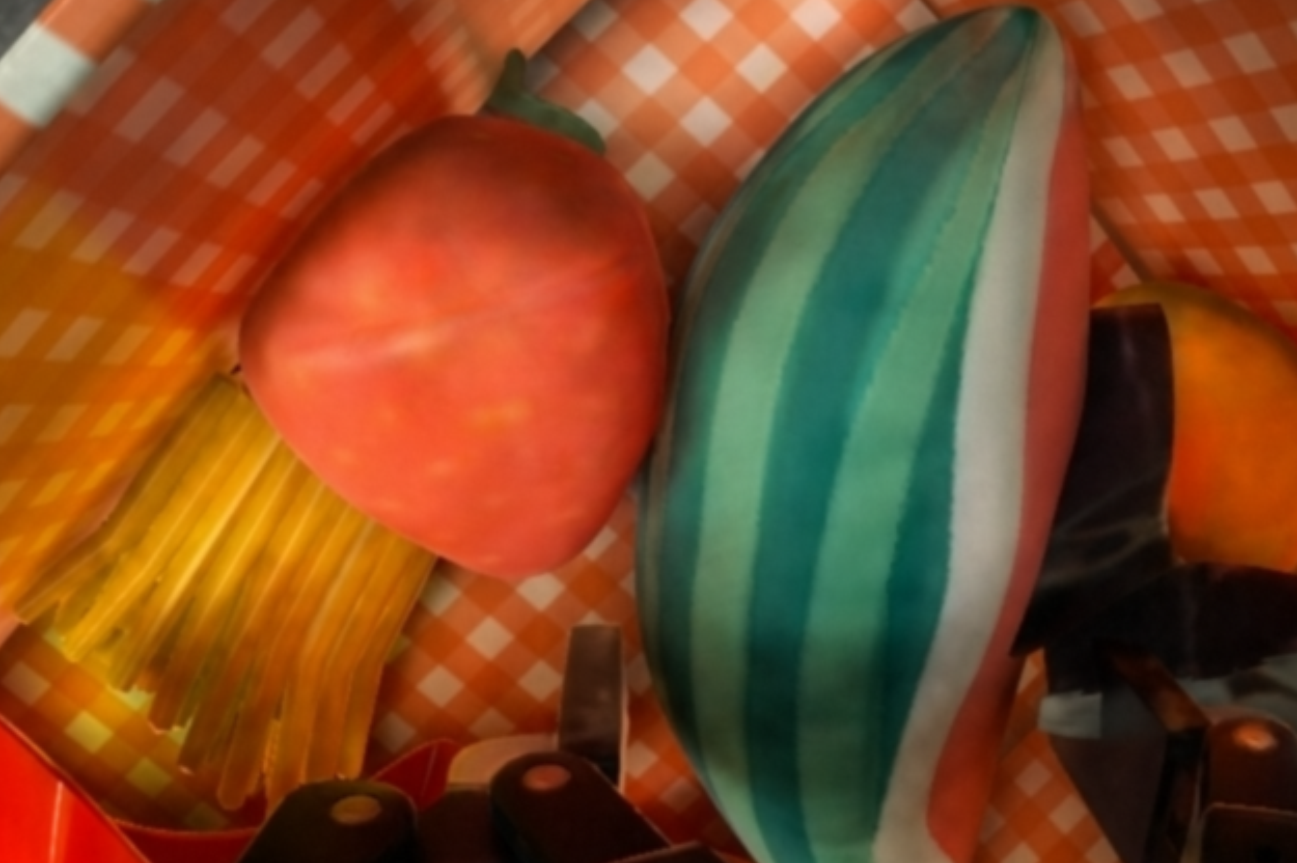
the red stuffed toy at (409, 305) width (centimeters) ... 4.5
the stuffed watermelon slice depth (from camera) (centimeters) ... 11.9
